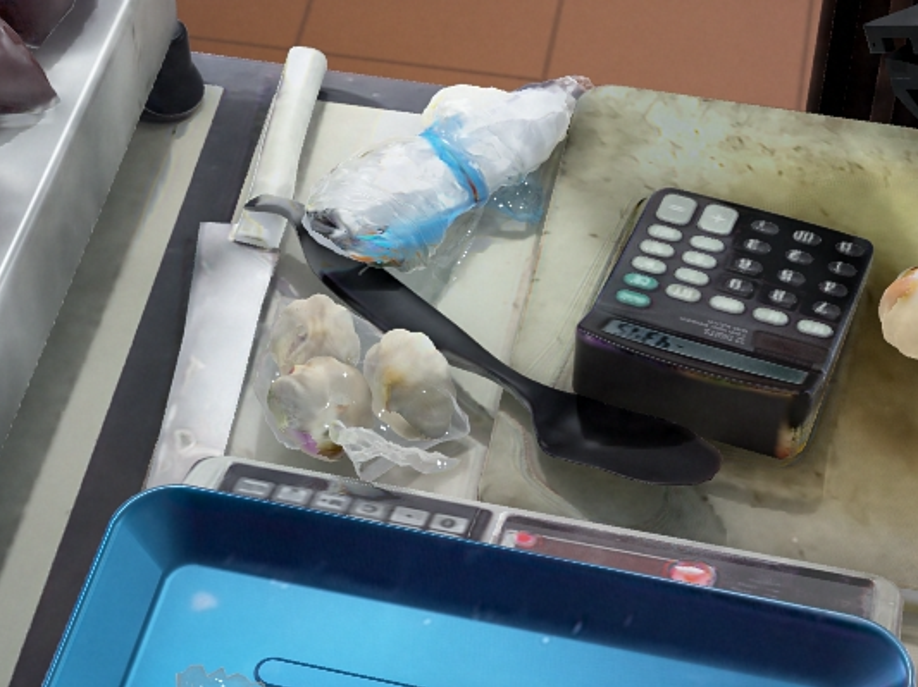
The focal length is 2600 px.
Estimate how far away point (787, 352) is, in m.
1.190
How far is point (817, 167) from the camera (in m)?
1.314
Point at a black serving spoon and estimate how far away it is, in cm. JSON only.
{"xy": [612, 434], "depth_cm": 118.8}
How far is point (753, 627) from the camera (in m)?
1.016
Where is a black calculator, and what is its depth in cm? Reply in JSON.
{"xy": [775, 305], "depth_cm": 121.5}
